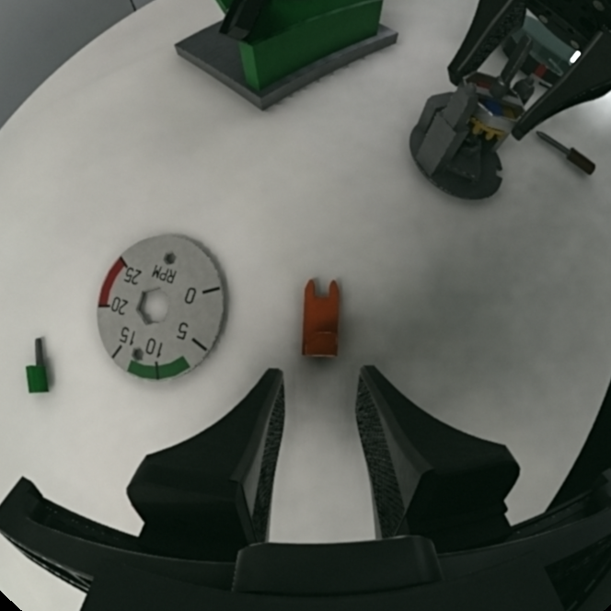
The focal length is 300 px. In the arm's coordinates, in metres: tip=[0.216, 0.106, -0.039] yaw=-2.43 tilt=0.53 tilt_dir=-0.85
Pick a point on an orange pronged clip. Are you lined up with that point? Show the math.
Orange pronged clip: pixel (322, 317)
Spot straight below the gripper: (319, 383)
Gap right in the image ≈ 0.001 m
Gap up in the image ≈ 0.031 m
Image right, in the arm's axes = (cos(yaw), sin(yaw)) = (cos(-2.43), sin(-2.43)) = (-0.757, -0.653)
Image up, in the arm's axes = (-sin(yaw), cos(yaw)) = (0.653, -0.757)
Move = gap right * image right + gap up * image up = 0.001 * (-0.757, -0.653) + 0.031 * (0.653, -0.757) = (0.019, -0.024) m
Goal = tip + move = (0.216, 0.106) + (0.019, -0.024) = (0.235, 0.082) m
Length of the move = sqrt(0.019^2 + (-0.024)^2) = 0.031 m
Lined up (within 0.02 m)? 0.031 >= 0.02, so no
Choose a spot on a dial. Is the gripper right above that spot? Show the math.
Dial: pixel (200, 281)
Spot straight below the gripper: (319, 383)
Gap right in the image ≈ -0.058 m
Gap up in the image ≈ 0.046 m
Image right, in the arm's axes = (cos(yaw), sin(yaw)) = (cos(-2.43), sin(-2.43)) = (-0.757, -0.653)
Image up, in the arm's axes = (-sin(yaw), cos(yaw)) = (0.653, -0.757)
Move = gap right * image right + gap up * image up = -0.058 * (-0.757, -0.653) + 0.046 * (0.653, -0.757) = (0.074, 0.003) m
Goal = tip + move = (0.216, 0.106) + (0.074, 0.003) = (0.290, 0.109) m
Length of the move = sqrt(0.074^2 + 0.003^2) = 0.074 m
Lined up (within 0.02 m)? 0.074 >= 0.02, so no
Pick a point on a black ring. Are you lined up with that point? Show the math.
Black ring: pixel (250, 2)
Spot straight below the gripper: (319, 383)
Gap right in the image ≈ -0.036 m
Gap up in the image ≈ 0.172 m
Image right, in the arm's axes = (cos(yaw), sin(yaw)) = (cos(-2.43), sin(-2.43)) = (-0.757, -0.653)
Image up, in the arm's axes = (-sin(yaw), cos(yaw)) = (0.653, -0.757)
Move = gap right * image right + gap up * image up = -0.036 * (-0.757, -0.653) + 0.172 * (0.653, -0.757) = (0.140, -0.107) m
Goal = tip + move = (0.216, 0.106) + (0.140, -0.107) = (0.356, -0.001) m
Length of the move = sqrt(0.140^2 + (-0.107)^2) = 0.176 m
Lined up (within 0.02 m)? 0.176 >= 0.02, so no
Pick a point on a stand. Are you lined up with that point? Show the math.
Stand: pixel (308, 48)
Spot straight below the gripper: (319, 383)
Gap right in the image ≈ -0.007 m
Gap up in the image ≈ 0.195 m
Image right, in the arm's axes = (cos(yaw), sin(yaw)) = (cos(-2.43), sin(-2.43)) = (-0.757, -0.653)
Image up, in the arm's axes = (-sin(yaw), cos(yaw)) = (0.653, -0.757)
Move = gap right * image right + gap up * image up = -0.007 * (-0.757, -0.653) + 0.195 * (0.653, -0.757) = (0.133, -0.143) m
Goal = tip + move = (0.216, 0.106) + (0.133, -0.143) = (0.349, -0.037) m
Length of the move = sqrt(0.133^2 + (-0.143)^2) = 0.195 m
Lined up (within 0.02 m)? 0.195 >= 0.02, so no
